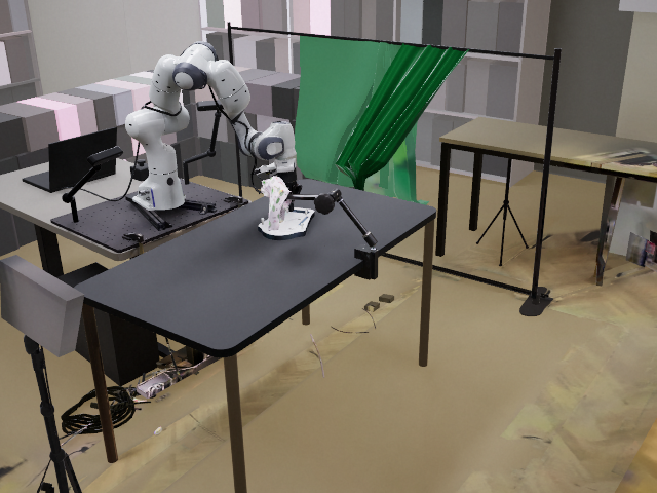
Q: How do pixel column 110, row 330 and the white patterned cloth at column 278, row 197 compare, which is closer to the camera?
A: white patterned cloth at column 278, row 197
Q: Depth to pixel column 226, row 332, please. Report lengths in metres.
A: 2.20
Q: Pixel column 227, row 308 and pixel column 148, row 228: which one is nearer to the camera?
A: pixel column 227, row 308
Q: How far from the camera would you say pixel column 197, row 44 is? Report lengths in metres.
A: 2.69
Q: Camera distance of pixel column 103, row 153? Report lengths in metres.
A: 2.63
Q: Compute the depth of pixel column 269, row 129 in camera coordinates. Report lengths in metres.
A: 2.84
